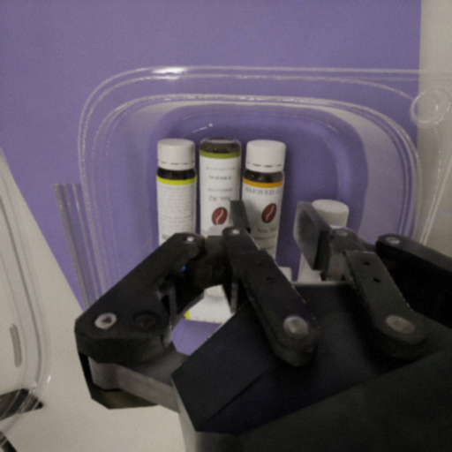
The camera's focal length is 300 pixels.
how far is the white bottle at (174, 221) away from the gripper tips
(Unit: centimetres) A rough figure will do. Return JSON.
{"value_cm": 6}
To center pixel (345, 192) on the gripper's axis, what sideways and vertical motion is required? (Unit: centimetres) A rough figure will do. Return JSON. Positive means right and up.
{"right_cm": 5, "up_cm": 1}
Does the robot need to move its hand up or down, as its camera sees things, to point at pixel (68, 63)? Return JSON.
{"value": "up"}
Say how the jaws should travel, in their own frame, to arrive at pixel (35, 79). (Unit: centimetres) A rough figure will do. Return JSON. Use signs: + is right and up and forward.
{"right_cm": -13, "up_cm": 7, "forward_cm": 6}
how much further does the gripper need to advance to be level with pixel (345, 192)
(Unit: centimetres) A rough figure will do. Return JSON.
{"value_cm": 2}
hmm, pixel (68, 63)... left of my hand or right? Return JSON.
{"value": "left"}
